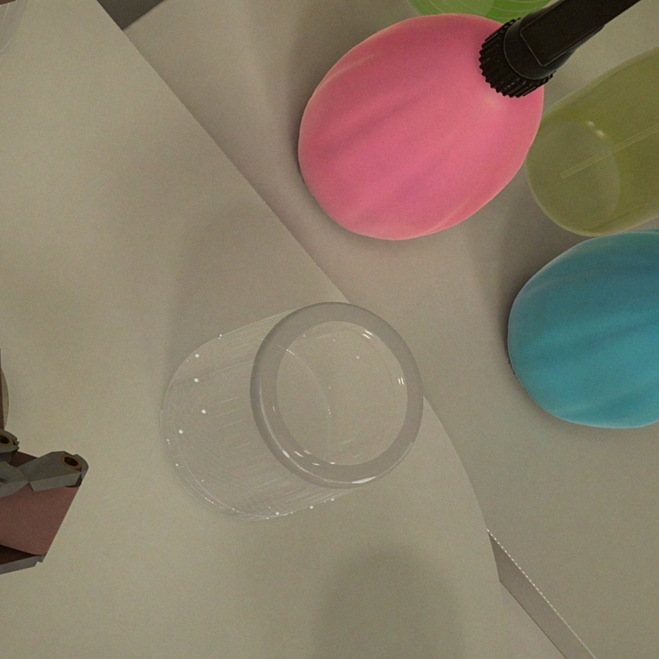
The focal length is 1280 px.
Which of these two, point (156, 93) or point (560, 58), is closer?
point (560, 58)

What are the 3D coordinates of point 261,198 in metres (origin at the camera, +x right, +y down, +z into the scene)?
(-0.030, -0.059, 0.579)

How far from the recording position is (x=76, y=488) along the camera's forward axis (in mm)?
330

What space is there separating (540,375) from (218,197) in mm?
174

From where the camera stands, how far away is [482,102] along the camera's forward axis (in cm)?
51.6

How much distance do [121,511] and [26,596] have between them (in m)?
0.050

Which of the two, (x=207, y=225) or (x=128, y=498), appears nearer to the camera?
(x=128, y=498)

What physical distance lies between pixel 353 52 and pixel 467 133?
7.8 centimetres

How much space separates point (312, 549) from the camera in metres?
0.556

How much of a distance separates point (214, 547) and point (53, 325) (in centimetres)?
11.4

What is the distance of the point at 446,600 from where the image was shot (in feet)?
1.899

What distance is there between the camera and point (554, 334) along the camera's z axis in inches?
23.33

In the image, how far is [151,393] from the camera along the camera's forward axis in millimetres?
538

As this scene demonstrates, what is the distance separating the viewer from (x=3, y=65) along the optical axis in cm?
53.9

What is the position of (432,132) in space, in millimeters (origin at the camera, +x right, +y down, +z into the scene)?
(42, -81, 527)

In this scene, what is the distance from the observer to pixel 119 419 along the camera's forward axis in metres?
0.530

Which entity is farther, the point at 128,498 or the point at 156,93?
the point at 156,93

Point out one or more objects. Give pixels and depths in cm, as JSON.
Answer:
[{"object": "pink spray bottle", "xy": [427, 165], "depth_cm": 53.9}]
